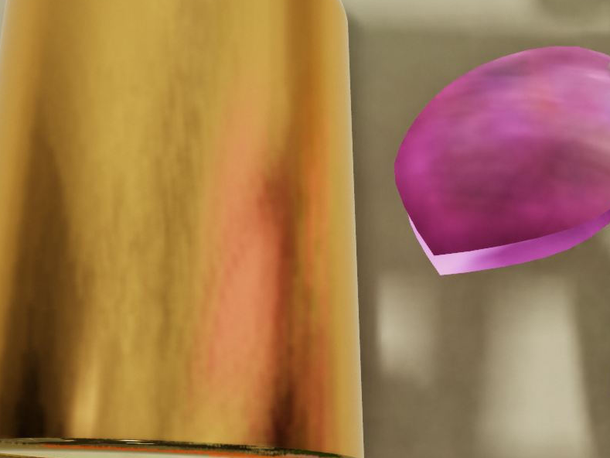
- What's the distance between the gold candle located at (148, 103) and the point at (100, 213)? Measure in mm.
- 14 millimeters.
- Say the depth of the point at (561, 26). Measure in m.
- 0.197 meters.
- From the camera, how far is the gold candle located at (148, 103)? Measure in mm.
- 129 millimeters.
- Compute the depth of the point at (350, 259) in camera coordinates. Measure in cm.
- 14.2 centimeters.
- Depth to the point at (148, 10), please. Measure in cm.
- 13.2 centimeters.
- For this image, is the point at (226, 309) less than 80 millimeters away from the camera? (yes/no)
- No.
